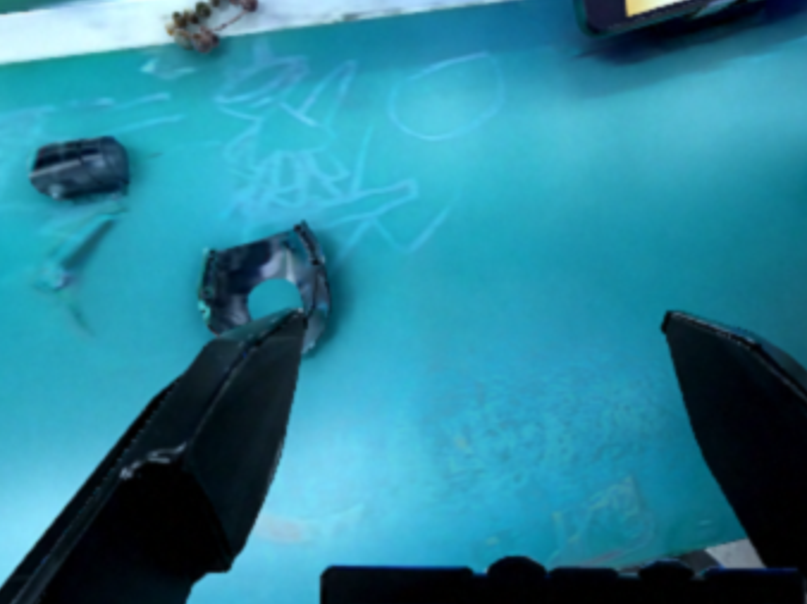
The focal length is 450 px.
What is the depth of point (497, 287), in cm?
20.9
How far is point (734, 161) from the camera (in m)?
0.236
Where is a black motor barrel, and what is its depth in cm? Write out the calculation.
Pixel: (91, 173)
Edge pixels: (73, 138), (83, 197)
Span in pixels = √((83 − 73)² + (197 − 138)²) = 60 px
Real span ≈ 2.7 cm
Distance = focal length × real span / span in pixels = 450 × 2.7 / 60 = 20.2 cm
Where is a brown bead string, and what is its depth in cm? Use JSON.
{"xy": [194, 39], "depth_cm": 24.0}
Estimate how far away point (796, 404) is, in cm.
6.6
